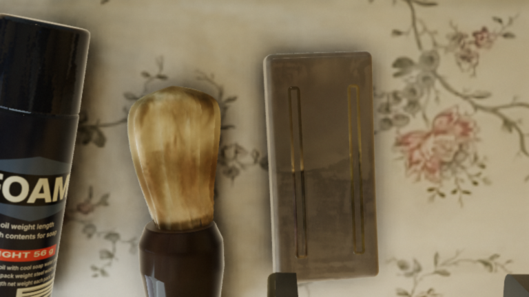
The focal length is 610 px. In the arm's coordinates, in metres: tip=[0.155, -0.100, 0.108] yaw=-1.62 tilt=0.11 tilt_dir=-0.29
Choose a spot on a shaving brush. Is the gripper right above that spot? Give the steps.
Shaving brush: at (183, 221)
Spot straight below the gripper: (345, 228)
Gap right in the picture ≈ -0.065 m
Gap up in the picture ≈ 0.005 m
Picture right, in the arm's axes = (cos(yaw), sin(yaw)) = (cos(-1.62), sin(-1.62)) = (-0.049, -0.999)
Picture up, in the arm's axes = (-sin(yaw), cos(yaw)) = (0.999, -0.049)
Move = gap right × picture right + gap up × picture up = -0.065 × (-0.049, -0.999) + 0.005 × (0.999, -0.049) = (0.008, 0.065) m
New position = tip + move = (0.155, -0.100) + (0.008, 0.065) = (0.163, -0.035) m
Distance to move = √(0.008² + 0.065²) = 0.065 m
Lined up (within 0.02 m)? 0.065 ≥ 0.02, so no
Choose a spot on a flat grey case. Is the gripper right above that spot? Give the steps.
Flat grey case: at (309, 197)
Spot straight below the gripper: (345, 228)
Gap right in the picture ≈ -0.015 m
Gap up in the picture ≈ 0.013 m
Picture right, in the arm's axes = (cos(yaw), sin(yaw)) = (cos(-1.62), sin(-1.62)) = (-0.049, -0.999)
Picture up, in the arm's axes = (-sin(yaw), cos(yaw)) = (0.999, -0.049)
Move = gap right × picture right + gap up × picture up = -0.015 × (-0.049, -0.999) + 0.013 × (0.999, -0.049) = (0.014, 0.014) m
New position = tip + move = (0.155, -0.100) + (0.014, 0.014) = (0.169, -0.086) m
Distance to move = √(0.014² + 0.014²) = 0.01980 m
Lined up (within 0.02 m)? 0.01980 < 0.02, so yes
